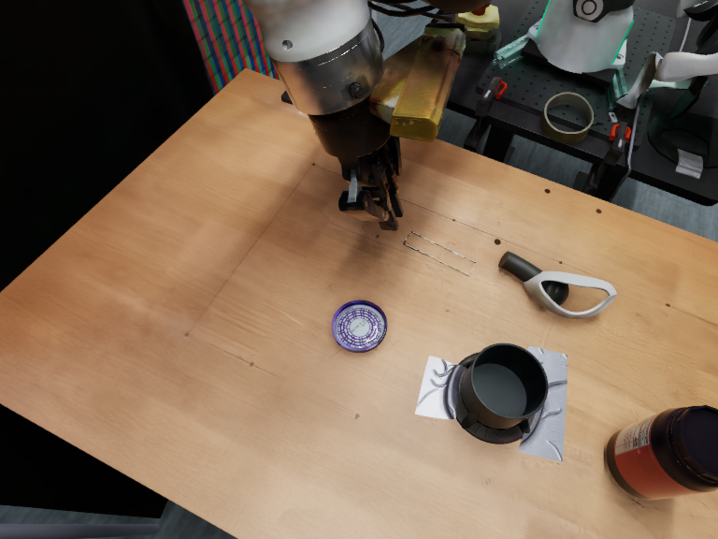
Prompt: How much further away from here is the surface at x=496, y=340 than the black cup at x=536, y=380?
Response: about 7.0 centimetres

Prompt: Work out how far the dark jar at x=684, y=445 is from the camera's viewpoint.
Response: about 33.8 centimetres

Prompt: How far away from the viewer does the surface at x=415, y=441 sit?
Response: about 47.0 centimetres

